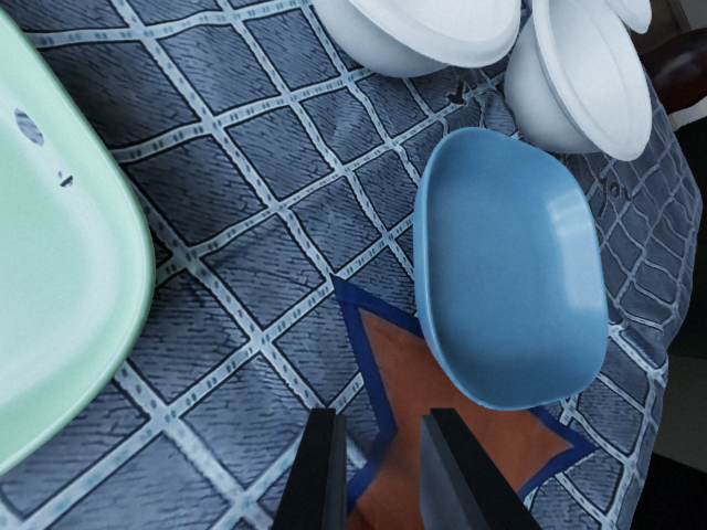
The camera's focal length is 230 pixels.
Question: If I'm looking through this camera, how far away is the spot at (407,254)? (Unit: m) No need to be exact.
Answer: 0.13

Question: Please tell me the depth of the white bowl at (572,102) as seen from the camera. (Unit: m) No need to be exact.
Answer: 0.13

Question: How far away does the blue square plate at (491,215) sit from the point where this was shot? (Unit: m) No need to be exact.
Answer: 0.16

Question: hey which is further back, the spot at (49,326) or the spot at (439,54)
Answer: spot at (439,54)

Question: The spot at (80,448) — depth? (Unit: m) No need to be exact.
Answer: 0.07

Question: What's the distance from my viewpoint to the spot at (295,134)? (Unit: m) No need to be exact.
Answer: 0.12

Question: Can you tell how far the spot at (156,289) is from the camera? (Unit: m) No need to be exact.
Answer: 0.08

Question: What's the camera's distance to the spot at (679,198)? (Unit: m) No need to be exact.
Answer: 0.28

